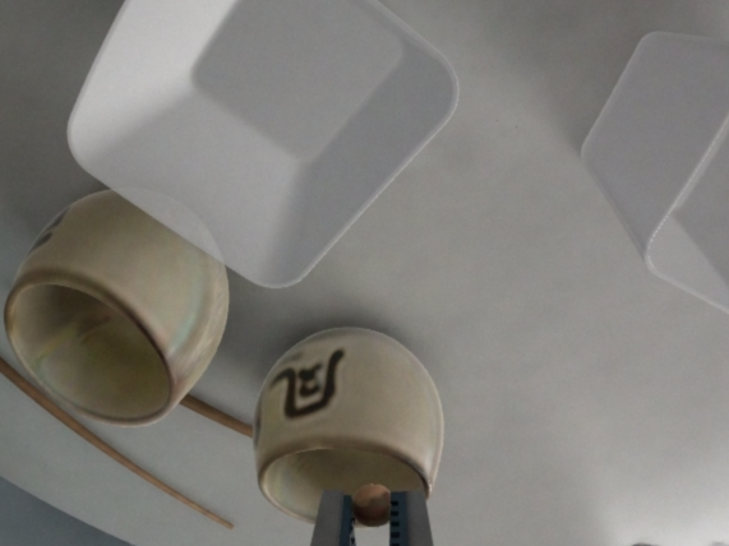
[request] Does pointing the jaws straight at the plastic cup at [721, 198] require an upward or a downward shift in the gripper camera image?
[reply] up
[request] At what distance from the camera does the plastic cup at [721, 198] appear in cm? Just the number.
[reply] 14.2
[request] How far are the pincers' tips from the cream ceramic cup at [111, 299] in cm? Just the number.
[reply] 9.4
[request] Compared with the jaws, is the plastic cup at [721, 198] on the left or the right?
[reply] right
